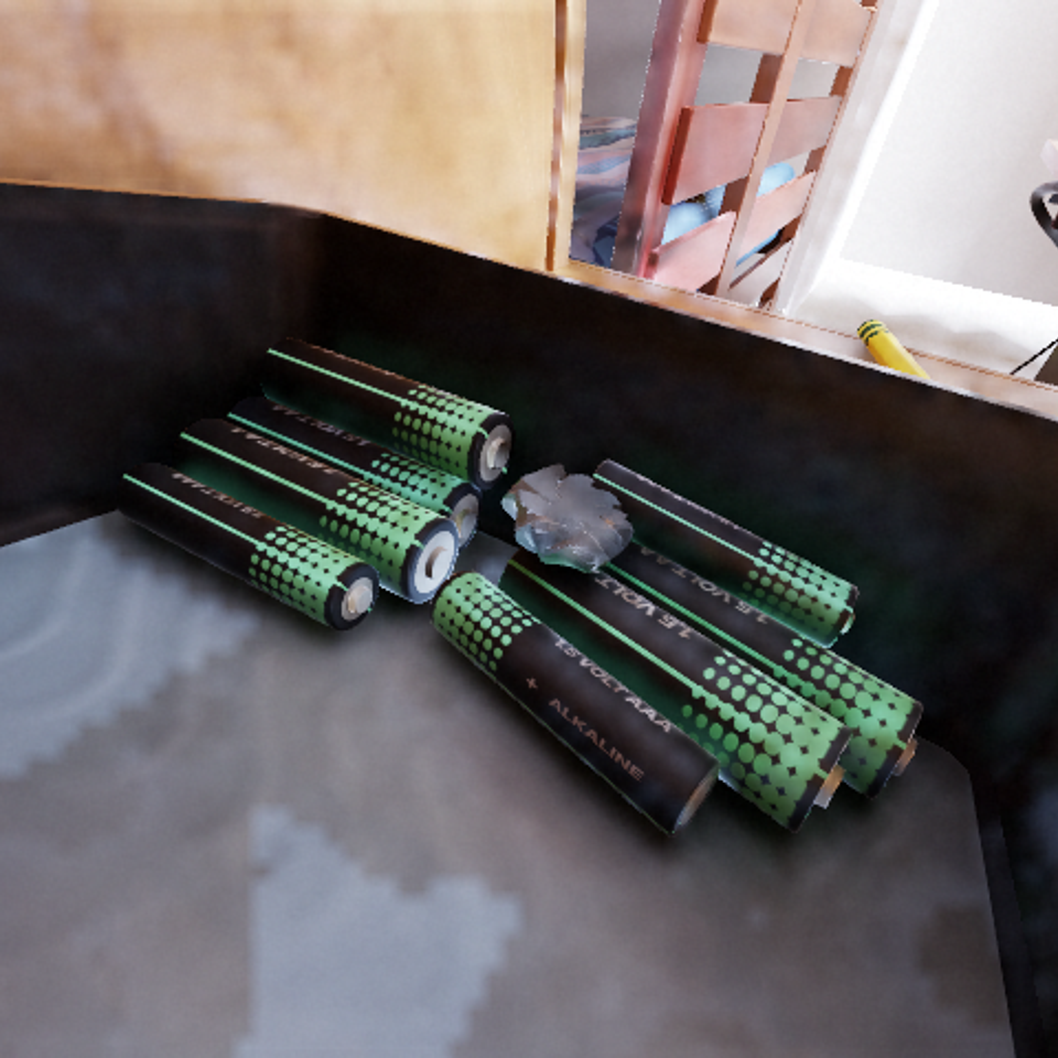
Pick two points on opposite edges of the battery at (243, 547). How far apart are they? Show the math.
Real span ≈ 1.0 cm
Endpoints: (231, 572), (262, 511)
Apparent span = √((262 − 231)² + (572 − 511)²) = 68 px
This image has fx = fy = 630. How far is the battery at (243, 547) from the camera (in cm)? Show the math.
Depth = focal length × real span ÷ apparent span = 630 × 1.0 ÷ 68 = 9.3 cm
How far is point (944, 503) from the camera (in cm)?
9.1
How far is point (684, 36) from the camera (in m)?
0.81
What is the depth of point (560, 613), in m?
0.09
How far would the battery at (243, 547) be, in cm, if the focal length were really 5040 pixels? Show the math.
Depth = focal length × real span ÷ apparent span = 5040 × 1.0 ÷ 68 = 74.1 cm
